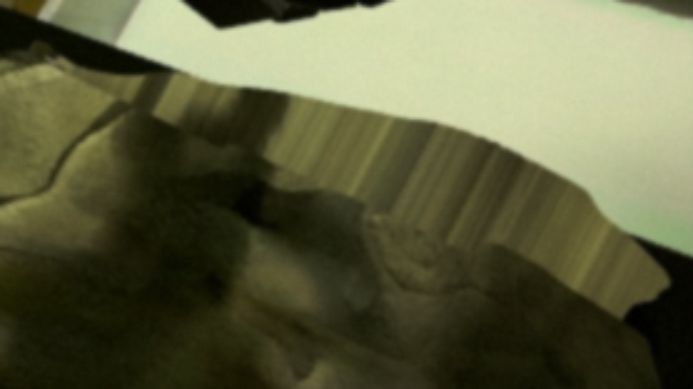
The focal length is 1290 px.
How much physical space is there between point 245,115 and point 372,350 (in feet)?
0.483

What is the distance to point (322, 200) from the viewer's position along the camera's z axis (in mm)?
542

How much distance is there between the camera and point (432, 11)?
87.2 cm

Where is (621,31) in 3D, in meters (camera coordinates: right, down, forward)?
(0.171, -0.102, 0.821)

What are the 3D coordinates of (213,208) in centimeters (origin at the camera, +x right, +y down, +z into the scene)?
(-5.8, 0.6, 56.0)

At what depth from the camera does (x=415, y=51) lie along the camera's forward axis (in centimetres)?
86.4

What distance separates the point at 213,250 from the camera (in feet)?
1.832

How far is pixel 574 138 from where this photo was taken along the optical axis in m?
0.804

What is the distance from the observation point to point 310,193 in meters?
0.546

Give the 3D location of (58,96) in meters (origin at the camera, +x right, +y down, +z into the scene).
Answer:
(-0.136, -0.047, 0.602)

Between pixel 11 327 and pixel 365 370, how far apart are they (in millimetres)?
161

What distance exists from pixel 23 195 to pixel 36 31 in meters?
0.254

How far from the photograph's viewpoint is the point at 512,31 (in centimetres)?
84.6

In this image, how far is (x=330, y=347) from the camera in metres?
0.534

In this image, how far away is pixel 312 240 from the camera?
539mm

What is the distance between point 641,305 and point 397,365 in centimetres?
14.9
